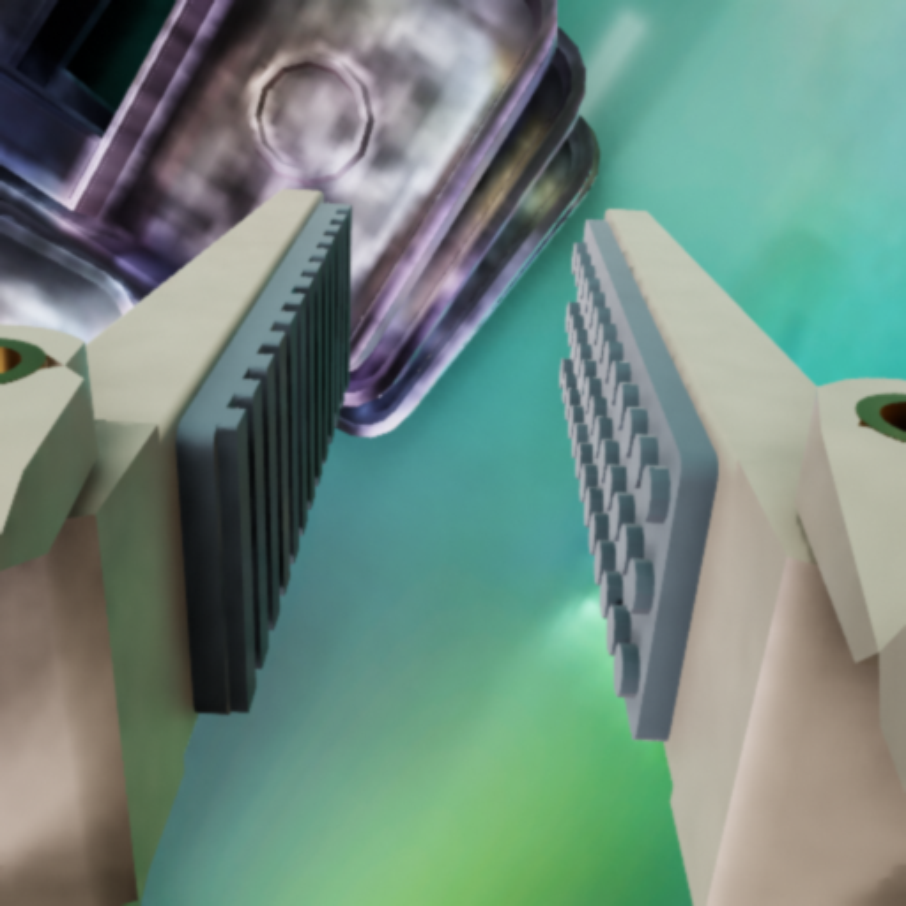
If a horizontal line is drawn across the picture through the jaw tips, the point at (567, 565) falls below it.
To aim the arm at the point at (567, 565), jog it 0.7 inches right and 2.5 inches down.
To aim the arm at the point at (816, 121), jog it 2.2 inches right and 0.3 inches up.
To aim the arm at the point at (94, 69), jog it 2.4 inches left and 0.6 inches up.
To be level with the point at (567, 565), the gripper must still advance 2.0 inches.
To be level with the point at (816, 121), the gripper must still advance 2.7 inches.
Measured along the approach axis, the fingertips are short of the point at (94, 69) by 3.1 inches.
